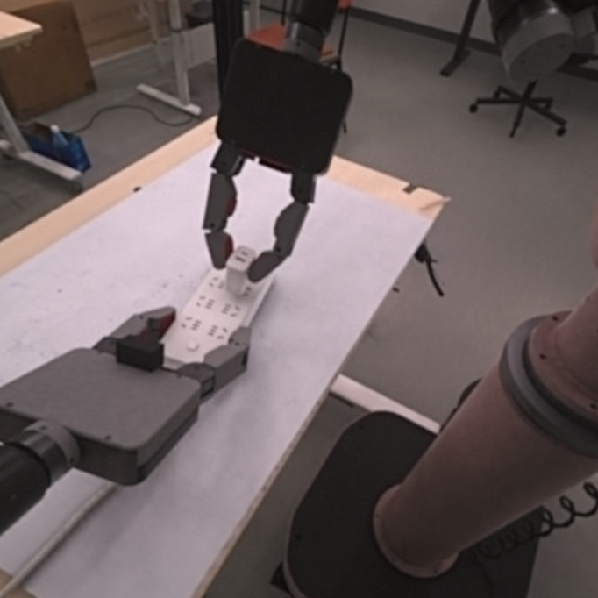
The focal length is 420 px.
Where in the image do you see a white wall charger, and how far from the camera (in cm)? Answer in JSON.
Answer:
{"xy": [240, 269], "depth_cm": 54.9}

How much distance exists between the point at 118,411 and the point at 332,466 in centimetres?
72.2

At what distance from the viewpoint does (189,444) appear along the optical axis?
1.564 ft

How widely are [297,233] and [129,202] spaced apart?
39.5 centimetres

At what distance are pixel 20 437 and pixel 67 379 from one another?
3.32 inches

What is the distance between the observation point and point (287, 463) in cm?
120.7

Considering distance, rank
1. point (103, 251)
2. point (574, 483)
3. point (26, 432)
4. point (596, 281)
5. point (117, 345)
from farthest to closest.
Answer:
point (596, 281), point (103, 251), point (574, 483), point (117, 345), point (26, 432)

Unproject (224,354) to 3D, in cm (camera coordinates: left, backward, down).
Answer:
(8.5, -47.2, 6.5)

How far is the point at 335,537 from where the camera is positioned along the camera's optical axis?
848 millimetres

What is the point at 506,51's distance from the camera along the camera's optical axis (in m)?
0.534

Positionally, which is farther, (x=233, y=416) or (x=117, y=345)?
(x=233, y=416)

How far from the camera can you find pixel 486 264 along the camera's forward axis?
1901 mm

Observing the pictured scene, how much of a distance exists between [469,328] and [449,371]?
0.245 meters

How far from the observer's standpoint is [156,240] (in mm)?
719

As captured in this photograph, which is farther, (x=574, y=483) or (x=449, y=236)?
(x=449, y=236)

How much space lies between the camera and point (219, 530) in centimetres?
41.5

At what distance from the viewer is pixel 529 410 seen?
15.52 inches

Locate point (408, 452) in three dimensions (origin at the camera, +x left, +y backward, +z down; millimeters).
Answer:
(-270, -991, 382)
